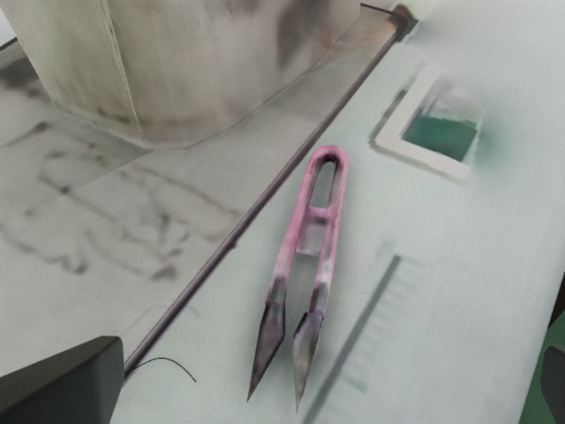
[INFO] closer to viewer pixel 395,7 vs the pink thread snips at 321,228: the pink thread snips at 321,228
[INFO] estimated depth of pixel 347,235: 19 centimeters
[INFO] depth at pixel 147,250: 19 centimeters
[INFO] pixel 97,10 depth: 17 centimeters
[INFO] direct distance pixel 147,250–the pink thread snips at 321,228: 6 centimeters
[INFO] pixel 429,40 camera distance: 28 centimeters
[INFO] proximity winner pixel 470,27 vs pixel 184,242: pixel 184,242
